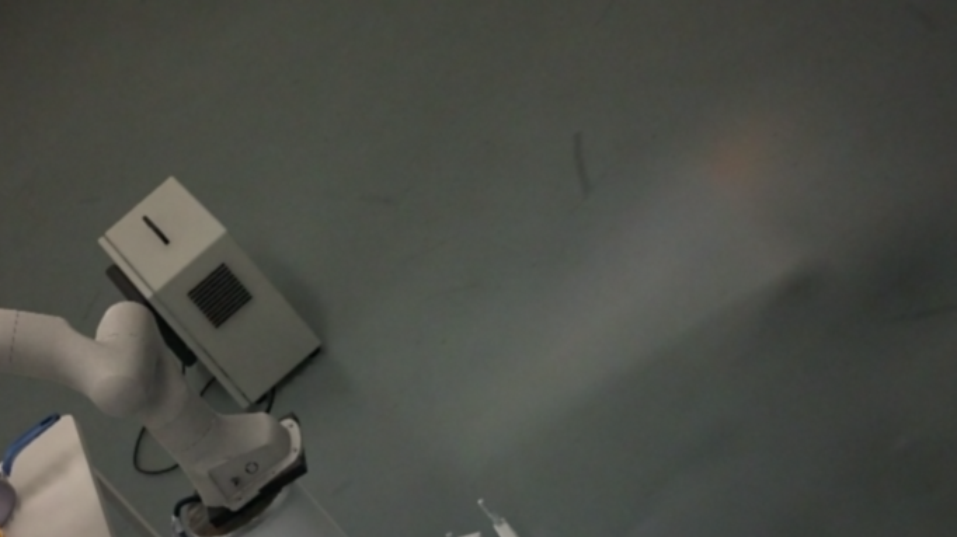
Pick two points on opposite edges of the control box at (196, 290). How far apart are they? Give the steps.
True span ≈ 60.7 cm
Edge pixels: (130, 211), (274, 385)
Span in pixels = √((274 − 130)² + (385 − 211)²) = 226 px
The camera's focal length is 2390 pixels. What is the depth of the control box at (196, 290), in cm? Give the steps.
Distance from the camera = focal length × true span / span in pixels = 2390 × 60.7 / 226 = 641.9 cm
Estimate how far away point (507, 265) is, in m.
5.86
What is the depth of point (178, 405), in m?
4.23
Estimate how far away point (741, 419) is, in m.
4.94
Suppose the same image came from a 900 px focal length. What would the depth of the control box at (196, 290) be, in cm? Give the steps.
Distance from the camera = focal length × true span / span in pixels = 900 × 60.7 / 226 = 241.7 cm
